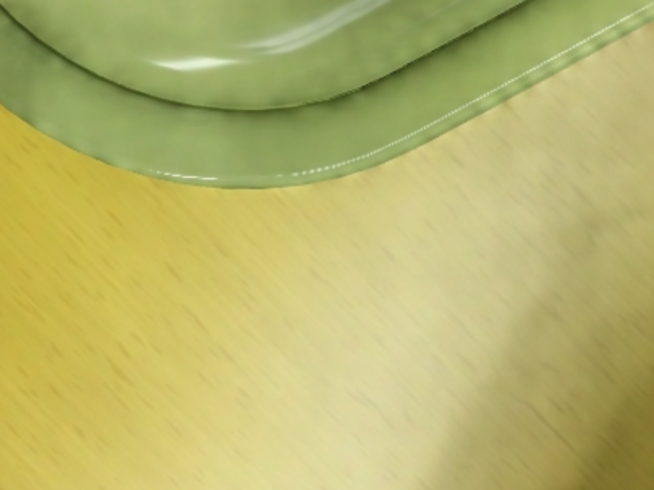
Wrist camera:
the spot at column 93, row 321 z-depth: 0.452 m
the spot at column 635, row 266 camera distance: 0.426 m
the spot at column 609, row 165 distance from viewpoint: 0.423 m
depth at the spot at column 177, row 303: 0.447 m
